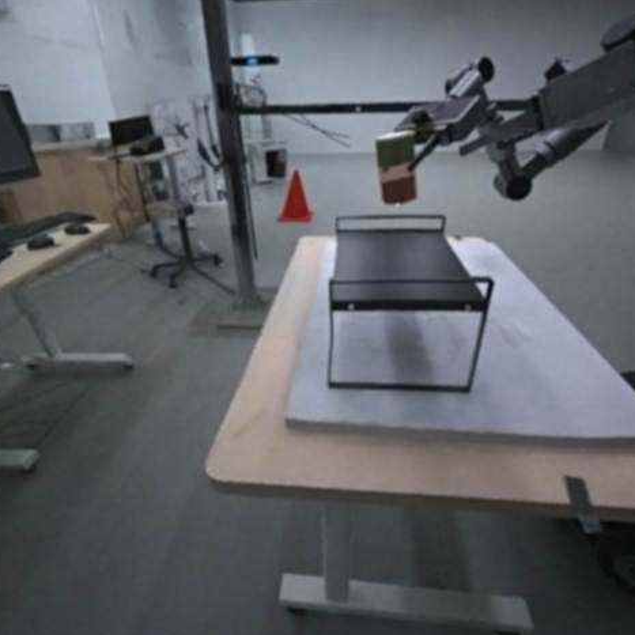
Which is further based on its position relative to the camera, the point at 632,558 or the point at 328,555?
the point at 632,558

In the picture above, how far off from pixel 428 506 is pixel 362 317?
1.321 ft

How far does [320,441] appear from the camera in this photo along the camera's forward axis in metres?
0.53

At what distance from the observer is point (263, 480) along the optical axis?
477 millimetres

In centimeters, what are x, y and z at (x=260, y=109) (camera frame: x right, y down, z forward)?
(-25.2, -92.2, 175.5)

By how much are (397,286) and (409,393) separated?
0.530 ft

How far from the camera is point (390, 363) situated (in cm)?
65.2

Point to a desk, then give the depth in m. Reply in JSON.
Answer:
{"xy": [2, 310], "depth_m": 1.541}

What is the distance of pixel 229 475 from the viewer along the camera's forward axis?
19.07 inches

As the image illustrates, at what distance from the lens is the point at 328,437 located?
537mm

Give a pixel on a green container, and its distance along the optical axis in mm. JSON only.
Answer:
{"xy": [392, 188], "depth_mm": 769}

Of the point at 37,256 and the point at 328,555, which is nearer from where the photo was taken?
the point at 328,555

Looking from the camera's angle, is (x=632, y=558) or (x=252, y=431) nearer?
(x=252, y=431)

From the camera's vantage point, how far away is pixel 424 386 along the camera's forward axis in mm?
591

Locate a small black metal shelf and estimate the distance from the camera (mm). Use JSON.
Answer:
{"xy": [362, 267], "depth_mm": 631}

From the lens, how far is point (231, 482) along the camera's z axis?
477mm

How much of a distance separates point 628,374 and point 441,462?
99.4cm

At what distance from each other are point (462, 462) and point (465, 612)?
22.69 inches

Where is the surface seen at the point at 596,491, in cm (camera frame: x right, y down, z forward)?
(32.5, 20.3, 45.3)

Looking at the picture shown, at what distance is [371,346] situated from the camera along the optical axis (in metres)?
0.70
